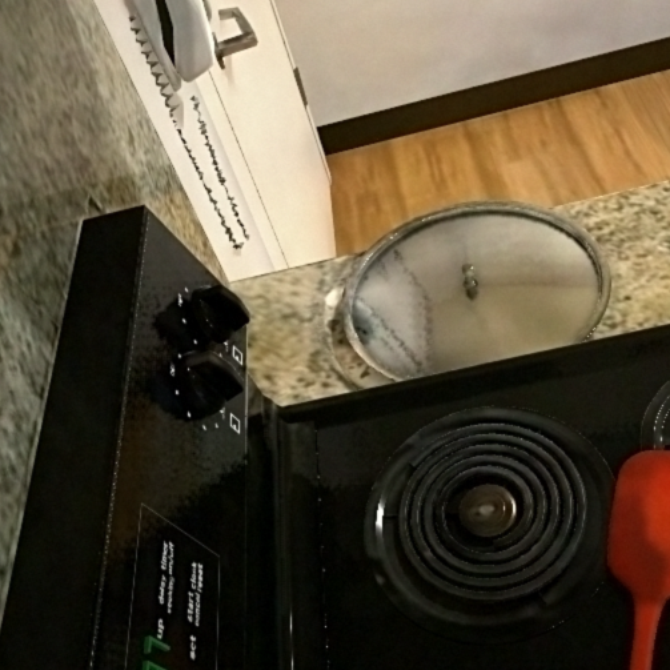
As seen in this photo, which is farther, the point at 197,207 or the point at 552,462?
the point at 197,207

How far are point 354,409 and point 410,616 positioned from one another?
0.221 metres

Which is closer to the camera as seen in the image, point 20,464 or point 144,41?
point 20,464

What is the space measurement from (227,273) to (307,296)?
0.561 feet

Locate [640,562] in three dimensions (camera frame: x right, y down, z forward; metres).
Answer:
(0.238, 0.177, 0.700)

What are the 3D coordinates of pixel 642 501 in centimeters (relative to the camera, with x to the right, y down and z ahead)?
(25.1, 13.6, 73.4)

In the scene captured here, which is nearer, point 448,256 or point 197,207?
point 448,256

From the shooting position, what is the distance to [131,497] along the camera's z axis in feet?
1.773

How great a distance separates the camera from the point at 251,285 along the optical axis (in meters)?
1.136

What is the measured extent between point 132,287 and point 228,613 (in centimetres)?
23.5

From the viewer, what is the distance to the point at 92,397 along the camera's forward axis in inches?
22.72

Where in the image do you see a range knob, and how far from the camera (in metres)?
(213, 392), 0.649 metres

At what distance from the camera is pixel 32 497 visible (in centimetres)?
53.4

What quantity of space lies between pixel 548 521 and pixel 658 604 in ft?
0.369

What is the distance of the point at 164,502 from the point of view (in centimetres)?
56.8

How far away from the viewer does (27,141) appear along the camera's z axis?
2.130 feet

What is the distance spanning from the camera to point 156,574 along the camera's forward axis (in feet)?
1.745

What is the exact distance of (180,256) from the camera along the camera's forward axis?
72.2 cm

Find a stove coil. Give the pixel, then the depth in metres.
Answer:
(497, 596), 0.712 metres
